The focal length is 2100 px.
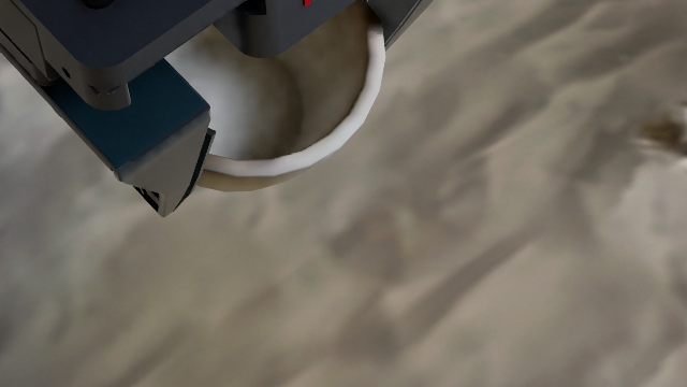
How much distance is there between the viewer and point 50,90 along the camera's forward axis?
36.7cm

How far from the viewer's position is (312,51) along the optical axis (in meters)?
0.455

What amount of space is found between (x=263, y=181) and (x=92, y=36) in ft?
0.296

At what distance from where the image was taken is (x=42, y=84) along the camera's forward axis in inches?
14.45

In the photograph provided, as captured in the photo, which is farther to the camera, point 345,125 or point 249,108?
point 249,108

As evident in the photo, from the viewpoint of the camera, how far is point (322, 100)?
453 millimetres

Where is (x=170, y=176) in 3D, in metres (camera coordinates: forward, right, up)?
(0.392, -0.032, 0.003)

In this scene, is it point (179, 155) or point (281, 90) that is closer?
point (179, 155)

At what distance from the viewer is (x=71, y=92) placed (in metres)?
0.367

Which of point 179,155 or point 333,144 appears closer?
point 179,155

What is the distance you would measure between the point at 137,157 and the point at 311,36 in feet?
0.333

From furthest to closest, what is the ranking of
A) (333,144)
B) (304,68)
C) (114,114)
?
1. (304,68)
2. (333,144)
3. (114,114)

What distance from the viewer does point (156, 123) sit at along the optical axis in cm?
36.3

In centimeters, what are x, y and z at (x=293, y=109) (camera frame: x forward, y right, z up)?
(46.2, -1.1, 1.9)

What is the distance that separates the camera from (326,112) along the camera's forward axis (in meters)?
0.448

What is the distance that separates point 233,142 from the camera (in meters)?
0.458

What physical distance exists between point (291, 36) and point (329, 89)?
0.084 m

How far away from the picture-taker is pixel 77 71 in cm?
34.2

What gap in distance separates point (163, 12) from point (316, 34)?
0.368ft

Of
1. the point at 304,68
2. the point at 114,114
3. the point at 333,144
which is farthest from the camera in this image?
the point at 304,68

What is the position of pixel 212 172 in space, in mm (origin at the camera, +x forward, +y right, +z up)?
(418, -26, 4)
